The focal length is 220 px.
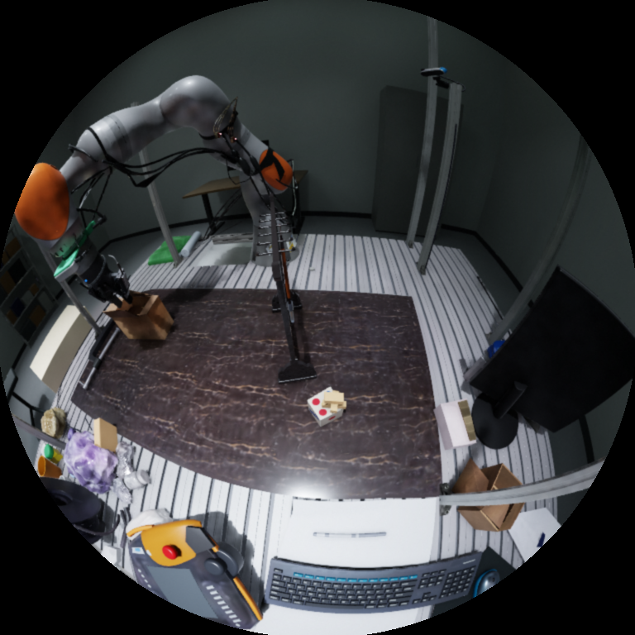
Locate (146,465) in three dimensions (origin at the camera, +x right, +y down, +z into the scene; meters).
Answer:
(-0.412, 0.358, 0.334)

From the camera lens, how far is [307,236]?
1.006 meters

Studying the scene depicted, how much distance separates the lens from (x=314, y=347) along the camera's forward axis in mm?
579

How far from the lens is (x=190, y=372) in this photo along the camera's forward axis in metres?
0.522

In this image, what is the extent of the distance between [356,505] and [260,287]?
0.699 meters

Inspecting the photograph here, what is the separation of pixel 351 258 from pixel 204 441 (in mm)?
803

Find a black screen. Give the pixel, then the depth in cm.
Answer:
[540, 373], 27.2 cm

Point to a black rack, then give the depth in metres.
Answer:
(297, 367), 0.462 metres

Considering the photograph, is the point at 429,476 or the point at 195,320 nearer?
the point at 429,476

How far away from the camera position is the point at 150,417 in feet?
1.387

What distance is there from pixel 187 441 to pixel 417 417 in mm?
534

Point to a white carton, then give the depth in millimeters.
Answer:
(451, 423), 380 millimeters

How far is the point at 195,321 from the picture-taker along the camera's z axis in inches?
25.59

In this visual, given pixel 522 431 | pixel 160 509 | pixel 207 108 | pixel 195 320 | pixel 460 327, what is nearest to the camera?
pixel 160 509

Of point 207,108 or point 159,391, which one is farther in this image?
point 159,391

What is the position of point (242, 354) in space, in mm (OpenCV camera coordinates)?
(-201, 99, 566)

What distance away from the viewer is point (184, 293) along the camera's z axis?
74.8 centimetres

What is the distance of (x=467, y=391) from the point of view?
0.465m

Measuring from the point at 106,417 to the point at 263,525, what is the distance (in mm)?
544

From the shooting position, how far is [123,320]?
1.722 feet

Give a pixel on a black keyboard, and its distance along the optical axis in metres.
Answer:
[283, 565], 0.212 metres
